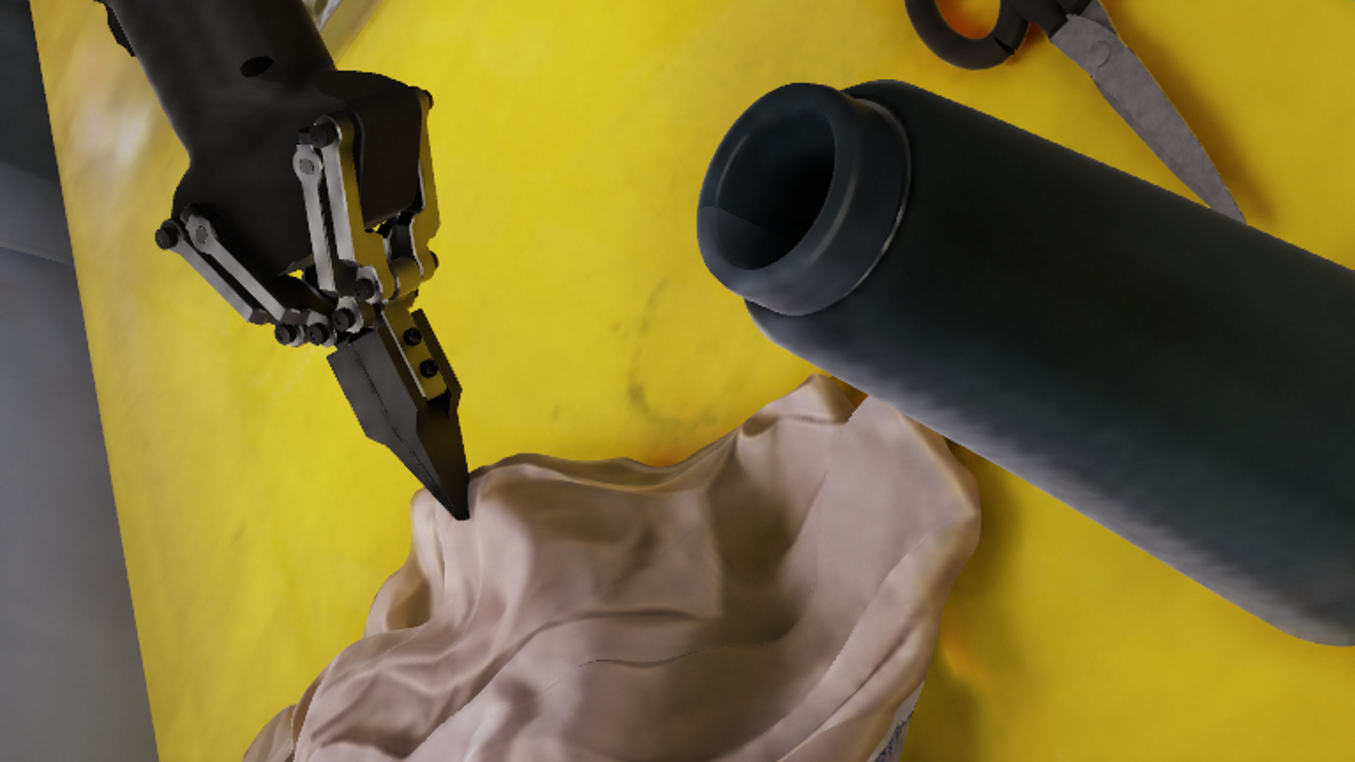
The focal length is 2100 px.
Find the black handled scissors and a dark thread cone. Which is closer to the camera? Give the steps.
Black handled scissors: pixel (1152, 115), depth ≈ 50.2 cm
Dark thread cone: pixel (935, 260), depth ≈ 32.1 cm
Compare the depths: 32.1 < 50.2
Closer to the camera: dark thread cone
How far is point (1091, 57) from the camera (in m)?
0.52
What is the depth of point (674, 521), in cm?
56.4
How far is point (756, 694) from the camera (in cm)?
52.4
